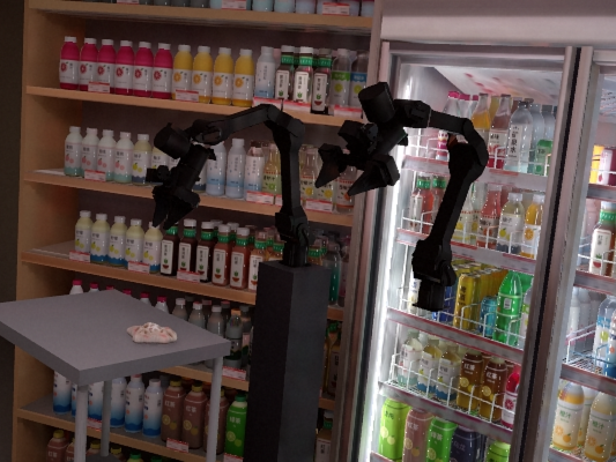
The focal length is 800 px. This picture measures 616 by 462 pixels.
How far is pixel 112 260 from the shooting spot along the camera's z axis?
289.5 centimetres

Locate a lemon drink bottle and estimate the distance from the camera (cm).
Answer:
(138,243), 285.0 cm

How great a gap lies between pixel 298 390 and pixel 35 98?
1.57 meters

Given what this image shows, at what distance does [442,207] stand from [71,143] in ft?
5.30

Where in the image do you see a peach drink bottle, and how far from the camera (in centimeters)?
(127, 150), 282.9 centimeters

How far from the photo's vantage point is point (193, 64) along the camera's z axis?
2.70m

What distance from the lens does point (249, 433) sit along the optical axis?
2.23 meters

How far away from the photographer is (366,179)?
152.4 centimetres

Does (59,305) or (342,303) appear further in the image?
(342,303)

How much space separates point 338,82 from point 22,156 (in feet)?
4.07

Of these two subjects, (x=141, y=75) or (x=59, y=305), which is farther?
(x=141, y=75)

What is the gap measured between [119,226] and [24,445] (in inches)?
40.50

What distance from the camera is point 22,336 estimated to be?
1.85 m

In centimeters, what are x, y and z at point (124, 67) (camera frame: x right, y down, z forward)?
(-64.0, -56.9, 279.2)

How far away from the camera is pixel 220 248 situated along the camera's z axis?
107.55 inches

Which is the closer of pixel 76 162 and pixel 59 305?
pixel 59 305

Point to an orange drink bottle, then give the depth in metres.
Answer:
(244, 101), 2.651 metres

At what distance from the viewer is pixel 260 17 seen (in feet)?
8.38

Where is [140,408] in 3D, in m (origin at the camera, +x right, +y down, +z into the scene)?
(-0.623, 0.660, 2.984)

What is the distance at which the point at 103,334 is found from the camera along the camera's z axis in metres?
1.91
